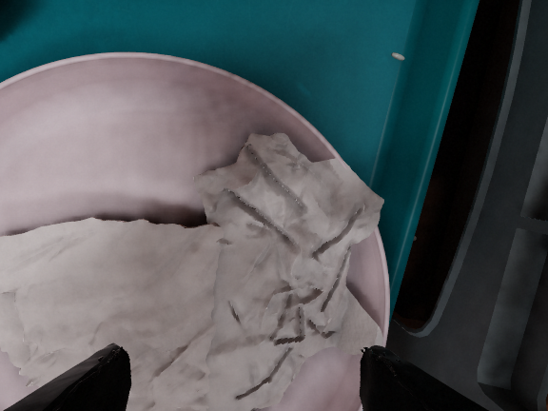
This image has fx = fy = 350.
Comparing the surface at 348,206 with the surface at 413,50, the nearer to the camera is the surface at 348,206.
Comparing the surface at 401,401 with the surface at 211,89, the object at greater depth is the surface at 211,89.
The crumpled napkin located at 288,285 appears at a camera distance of 13.3cm.
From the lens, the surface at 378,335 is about 13.6cm away.
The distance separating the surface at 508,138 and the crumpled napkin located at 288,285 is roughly 8.6cm.
